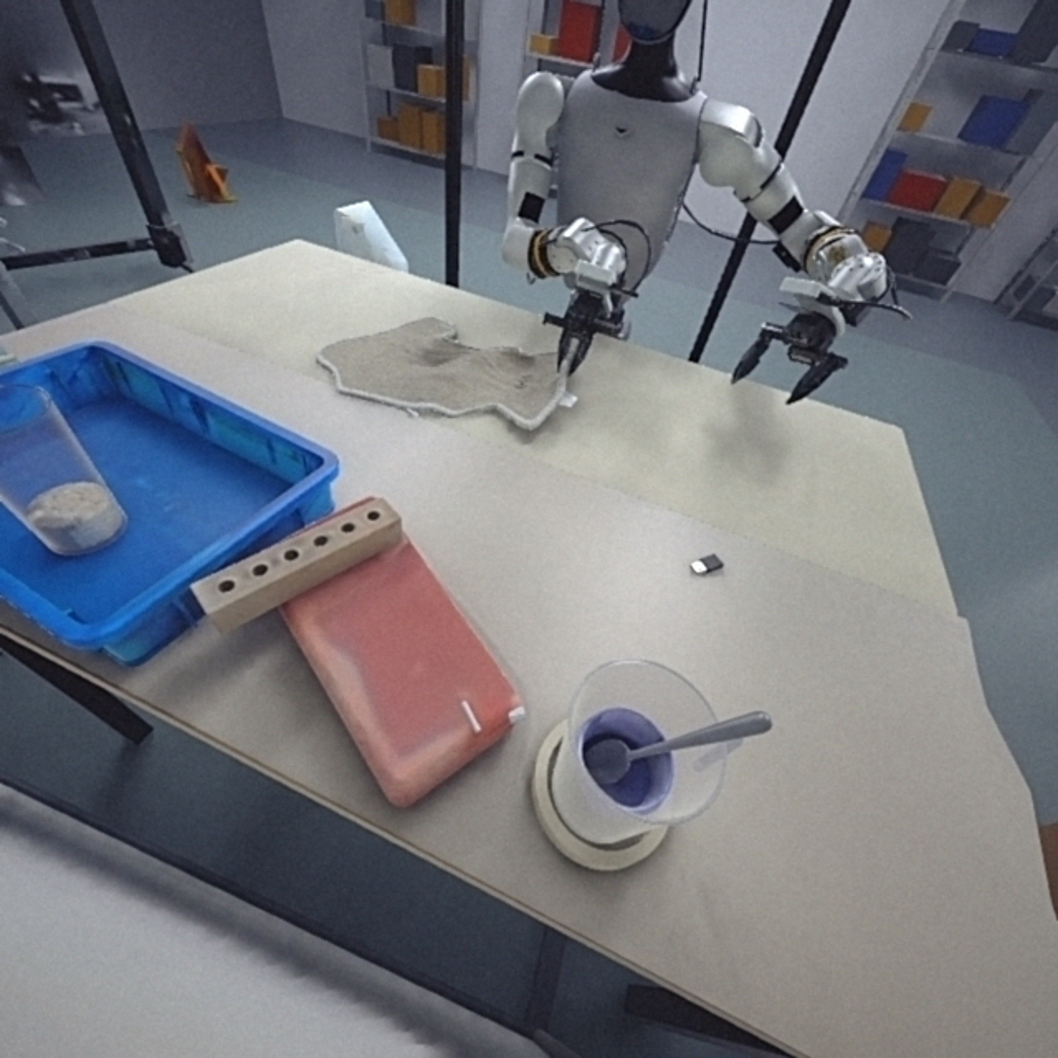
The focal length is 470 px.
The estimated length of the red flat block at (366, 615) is 0.181m.
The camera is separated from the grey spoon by 0.306m.
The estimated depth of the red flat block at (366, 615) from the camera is 0.366m.
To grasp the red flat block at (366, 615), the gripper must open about 0.108m.
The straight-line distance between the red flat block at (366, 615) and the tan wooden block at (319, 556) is 0.058m.
